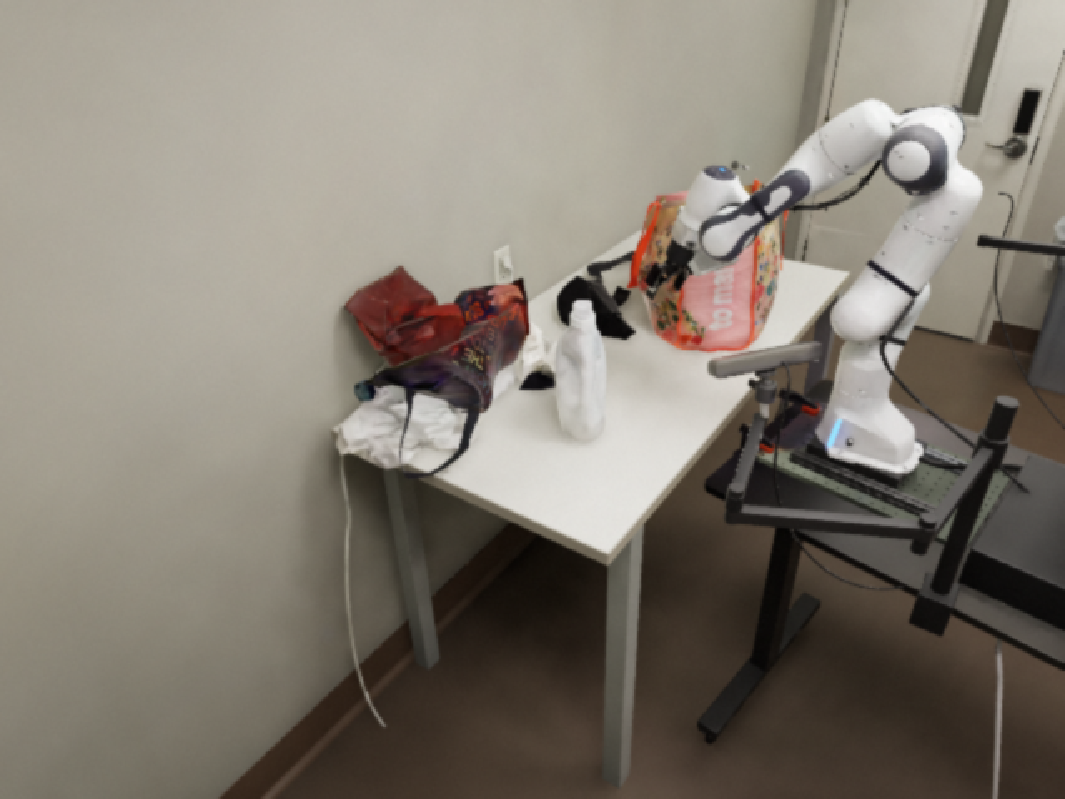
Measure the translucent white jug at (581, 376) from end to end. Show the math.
Physical span ≈ 27.7 cm
Opposite edges: (581, 319), (581, 441)
Span in the image = 441 - 319 = 122 px
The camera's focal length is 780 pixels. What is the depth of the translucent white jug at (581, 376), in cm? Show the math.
Depth = focal length * physical span / span in the image = 780 * 27.7 / 122 = 177.1 cm
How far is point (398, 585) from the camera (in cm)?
228.6
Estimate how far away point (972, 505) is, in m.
1.303
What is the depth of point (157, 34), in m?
1.263
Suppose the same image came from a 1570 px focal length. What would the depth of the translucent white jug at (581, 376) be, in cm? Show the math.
Depth = focal length * physical span / span in the image = 1570 * 27.7 / 122 = 356.5 cm
